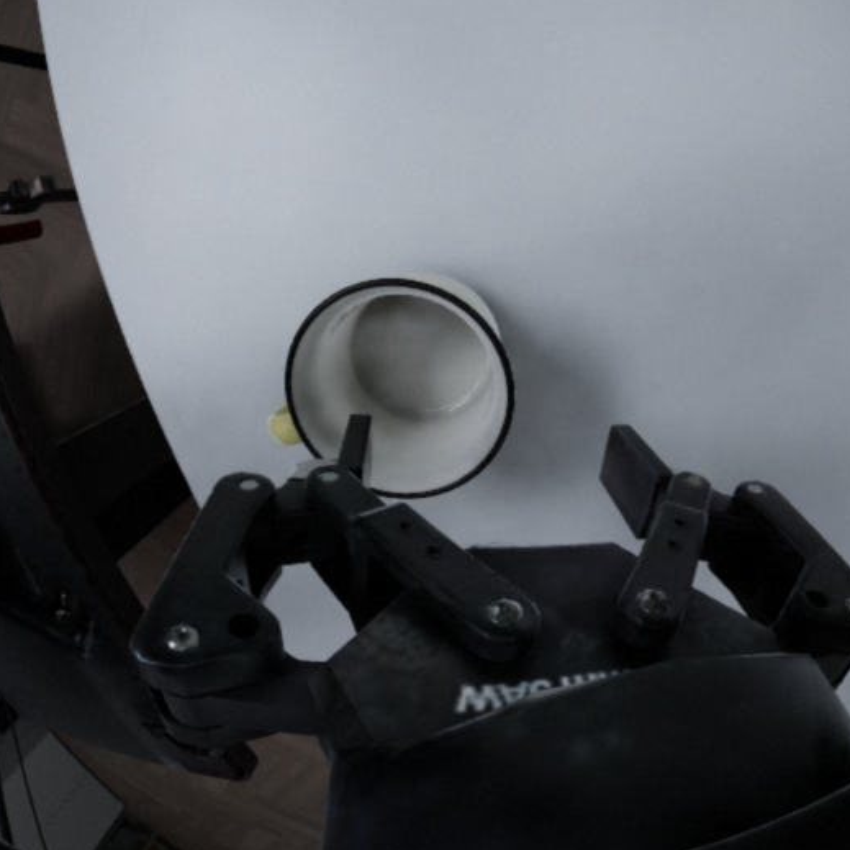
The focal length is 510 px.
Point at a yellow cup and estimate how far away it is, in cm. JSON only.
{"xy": [415, 400], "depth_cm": 28.7}
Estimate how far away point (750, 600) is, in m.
0.095
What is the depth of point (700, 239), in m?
0.238
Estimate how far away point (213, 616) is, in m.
0.071
